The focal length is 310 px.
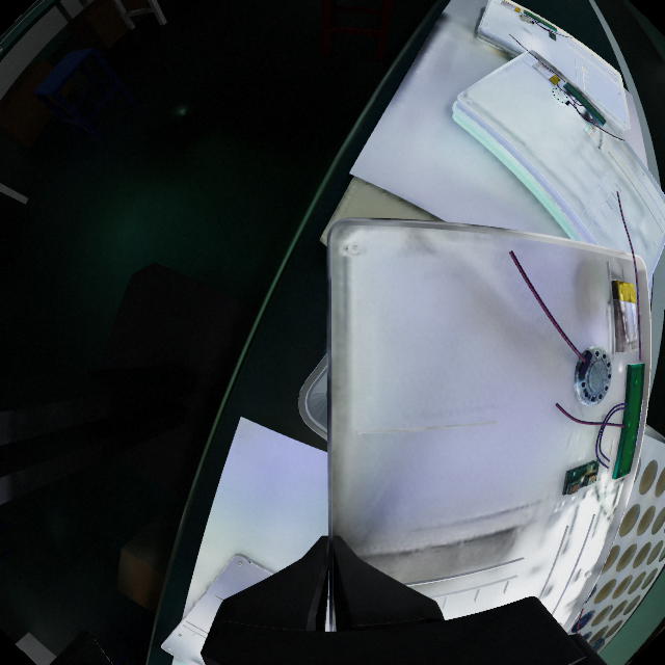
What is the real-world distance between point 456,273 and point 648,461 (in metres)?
0.257

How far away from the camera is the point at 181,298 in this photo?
0.764 metres

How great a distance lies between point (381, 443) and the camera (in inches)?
4.44

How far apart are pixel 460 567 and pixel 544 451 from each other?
0.071 meters

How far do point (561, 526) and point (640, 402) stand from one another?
0.276 ft

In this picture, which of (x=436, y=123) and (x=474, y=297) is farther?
(x=436, y=123)

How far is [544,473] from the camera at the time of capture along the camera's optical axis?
0.112 meters

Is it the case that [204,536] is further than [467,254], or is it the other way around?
[204,536]

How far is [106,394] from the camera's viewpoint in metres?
0.383

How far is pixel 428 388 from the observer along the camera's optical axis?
11.3 cm

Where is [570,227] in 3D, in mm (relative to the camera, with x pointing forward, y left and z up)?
(225, -234, 104)

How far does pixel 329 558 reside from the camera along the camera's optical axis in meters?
0.107

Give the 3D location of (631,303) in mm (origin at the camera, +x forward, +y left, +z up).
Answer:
(110, -163, 16)

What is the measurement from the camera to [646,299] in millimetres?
109

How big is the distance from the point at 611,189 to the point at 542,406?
293 mm

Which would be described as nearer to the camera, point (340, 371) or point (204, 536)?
point (340, 371)

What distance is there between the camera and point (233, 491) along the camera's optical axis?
0.239m
